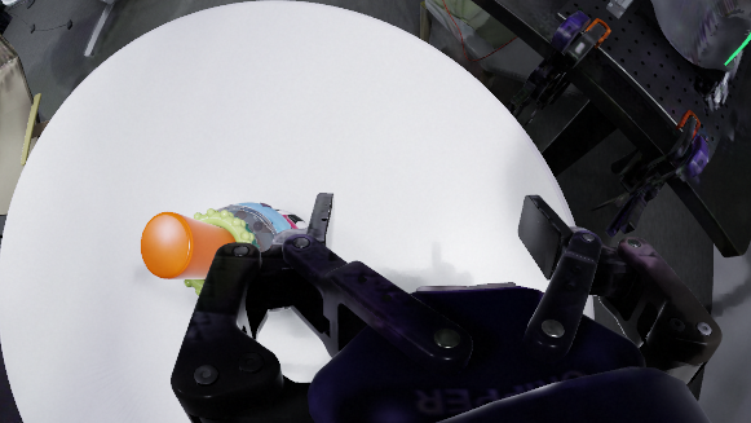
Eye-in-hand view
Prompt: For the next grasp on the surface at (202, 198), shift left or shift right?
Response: left

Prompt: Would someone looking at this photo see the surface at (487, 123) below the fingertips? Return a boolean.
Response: false

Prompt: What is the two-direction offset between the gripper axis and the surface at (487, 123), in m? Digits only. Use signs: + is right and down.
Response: 0.106, 0.022

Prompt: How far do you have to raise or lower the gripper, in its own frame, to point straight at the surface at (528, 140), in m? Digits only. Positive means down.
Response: 0.035

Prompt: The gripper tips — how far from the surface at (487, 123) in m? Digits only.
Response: 0.247

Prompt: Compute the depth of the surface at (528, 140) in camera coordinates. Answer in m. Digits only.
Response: 0.375

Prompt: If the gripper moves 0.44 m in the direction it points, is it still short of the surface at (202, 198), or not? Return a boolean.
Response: false

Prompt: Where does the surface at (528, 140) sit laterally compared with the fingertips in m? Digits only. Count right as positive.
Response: 0.149

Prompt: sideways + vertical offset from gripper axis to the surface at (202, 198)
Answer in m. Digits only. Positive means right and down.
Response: -0.216, 0.108

